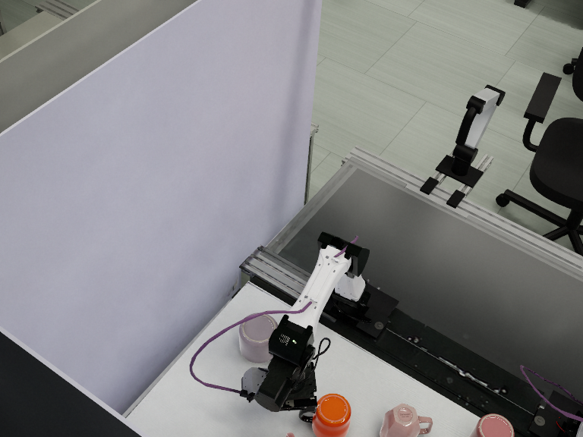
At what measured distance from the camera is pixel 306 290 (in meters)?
1.429

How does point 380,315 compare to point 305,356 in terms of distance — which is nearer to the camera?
point 305,356

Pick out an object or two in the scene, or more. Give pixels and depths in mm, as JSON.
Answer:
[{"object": "dusty pink mug", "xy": [399, 422], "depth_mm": 1575}]

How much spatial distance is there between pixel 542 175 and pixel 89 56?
6.139 ft

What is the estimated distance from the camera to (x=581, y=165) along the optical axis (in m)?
2.699

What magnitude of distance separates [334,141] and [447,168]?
1219mm

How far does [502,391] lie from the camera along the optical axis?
1765 mm

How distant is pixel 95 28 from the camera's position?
4.188 ft

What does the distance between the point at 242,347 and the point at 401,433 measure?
431 mm

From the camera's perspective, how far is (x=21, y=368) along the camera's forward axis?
2.821ft

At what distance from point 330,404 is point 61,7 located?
6.259 ft

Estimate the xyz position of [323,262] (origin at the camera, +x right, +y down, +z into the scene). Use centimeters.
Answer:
(6.5, 8.7, 145.3)

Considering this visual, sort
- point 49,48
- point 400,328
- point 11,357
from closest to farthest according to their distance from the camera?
point 11,357 → point 49,48 → point 400,328

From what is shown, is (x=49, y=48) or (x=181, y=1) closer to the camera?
(x=49, y=48)

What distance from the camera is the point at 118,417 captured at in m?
0.751

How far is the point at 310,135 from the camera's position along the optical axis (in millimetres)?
2361

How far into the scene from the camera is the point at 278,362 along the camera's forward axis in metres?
1.415

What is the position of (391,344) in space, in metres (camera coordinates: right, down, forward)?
(0.254, 0.321, 1.842)
